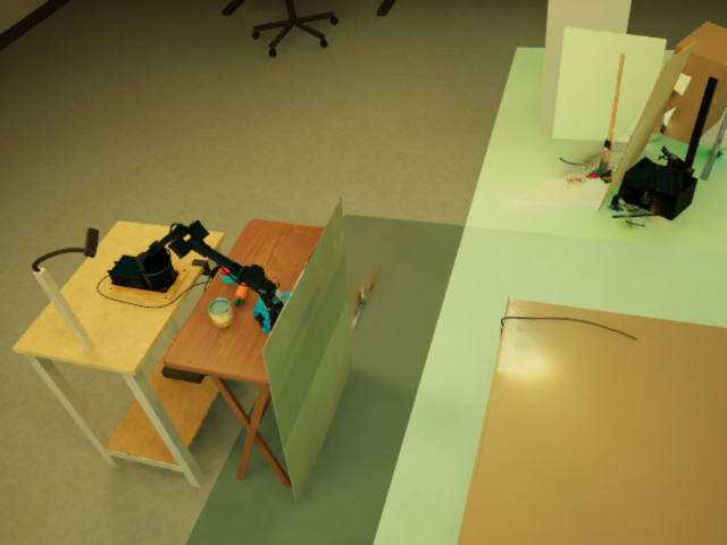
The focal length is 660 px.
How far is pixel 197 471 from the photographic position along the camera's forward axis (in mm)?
2244

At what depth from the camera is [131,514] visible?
224.4 cm

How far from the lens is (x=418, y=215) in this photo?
125.60 inches

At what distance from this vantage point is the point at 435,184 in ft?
10.980

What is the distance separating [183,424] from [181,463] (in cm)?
17.2

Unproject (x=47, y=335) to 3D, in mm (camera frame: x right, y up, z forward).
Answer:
(-930, -185, 1930)

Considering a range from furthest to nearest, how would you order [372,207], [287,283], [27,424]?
[372,207], [27,424], [287,283]

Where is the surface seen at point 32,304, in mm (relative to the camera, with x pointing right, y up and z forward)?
(-1551, -152, 3076)

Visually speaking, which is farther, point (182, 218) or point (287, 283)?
point (182, 218)

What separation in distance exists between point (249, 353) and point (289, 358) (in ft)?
0.354

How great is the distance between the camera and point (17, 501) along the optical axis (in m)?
2.337

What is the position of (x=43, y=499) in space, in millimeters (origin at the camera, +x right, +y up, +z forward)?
(-1135, -804, 2331)

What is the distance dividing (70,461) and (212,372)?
3.474 feet

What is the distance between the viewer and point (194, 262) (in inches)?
81.36

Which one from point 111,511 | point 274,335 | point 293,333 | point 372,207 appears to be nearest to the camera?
point 274,335

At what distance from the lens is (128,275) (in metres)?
1.981

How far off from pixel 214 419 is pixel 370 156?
1.745 m

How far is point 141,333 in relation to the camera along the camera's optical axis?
1888mm

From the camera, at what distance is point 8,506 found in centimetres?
232.5

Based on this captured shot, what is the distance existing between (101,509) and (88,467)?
7.70 inches

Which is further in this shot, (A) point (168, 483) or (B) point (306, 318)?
(A) point (168, 483)

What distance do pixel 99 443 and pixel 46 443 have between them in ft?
1.263
